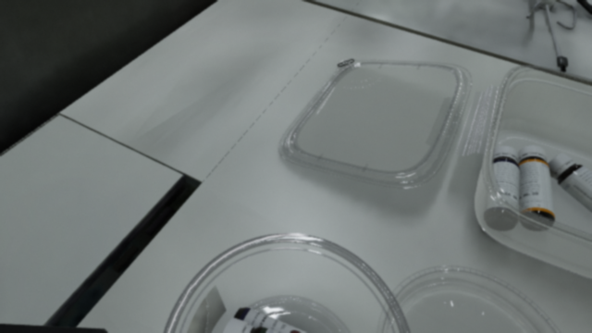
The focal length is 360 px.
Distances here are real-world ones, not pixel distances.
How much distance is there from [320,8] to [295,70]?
0.487 feet

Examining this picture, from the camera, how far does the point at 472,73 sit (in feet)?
1.39

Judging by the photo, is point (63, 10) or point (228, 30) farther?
point (228, 30)

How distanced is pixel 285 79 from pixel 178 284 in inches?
9.66

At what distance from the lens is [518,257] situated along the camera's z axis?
27.7 centimetres

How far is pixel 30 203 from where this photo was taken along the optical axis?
28.8 cm

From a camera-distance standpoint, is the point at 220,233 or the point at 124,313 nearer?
the point at 124,313

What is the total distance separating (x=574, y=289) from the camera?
0.860 feet

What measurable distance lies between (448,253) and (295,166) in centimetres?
14.3

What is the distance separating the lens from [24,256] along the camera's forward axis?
0.855ft

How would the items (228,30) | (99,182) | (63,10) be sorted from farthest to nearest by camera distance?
(228,30) → (63,10) → (99,182)

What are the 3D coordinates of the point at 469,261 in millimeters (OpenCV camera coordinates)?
(132, 72, 273)

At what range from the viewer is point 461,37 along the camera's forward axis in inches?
18.59

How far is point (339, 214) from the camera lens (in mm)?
295

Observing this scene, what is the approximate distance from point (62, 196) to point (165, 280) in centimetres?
12.0

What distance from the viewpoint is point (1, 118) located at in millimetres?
338

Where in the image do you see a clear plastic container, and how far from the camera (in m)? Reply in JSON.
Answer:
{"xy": [346, 123], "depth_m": 0.335}

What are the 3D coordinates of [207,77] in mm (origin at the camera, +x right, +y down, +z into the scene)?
(-98, -99, 399)
